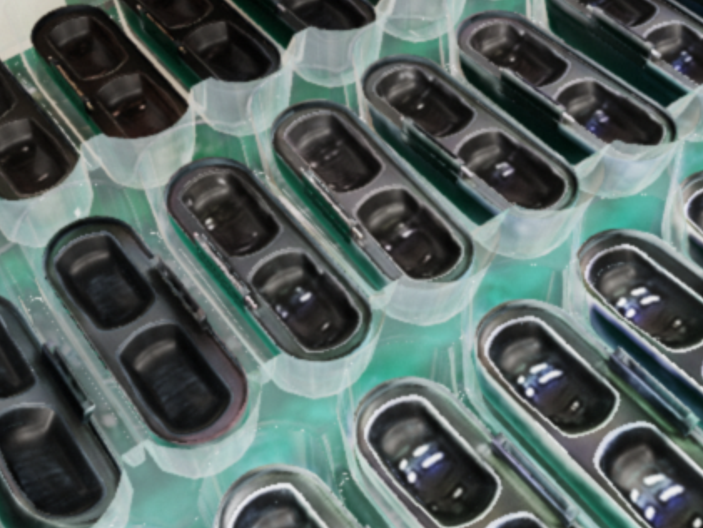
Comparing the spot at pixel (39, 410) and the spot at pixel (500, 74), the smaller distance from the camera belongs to the spot at pixel (39, 410).
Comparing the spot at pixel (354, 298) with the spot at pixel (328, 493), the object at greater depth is the spot at pixel (354, 298).
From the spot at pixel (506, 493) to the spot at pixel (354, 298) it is 5 centimeters.
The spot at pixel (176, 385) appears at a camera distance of 19 centimeters.
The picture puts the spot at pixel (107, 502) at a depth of 17 centimeters.
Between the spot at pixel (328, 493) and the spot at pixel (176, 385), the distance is 4 centimeters.
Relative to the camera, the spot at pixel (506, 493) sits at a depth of 17 centimeters.
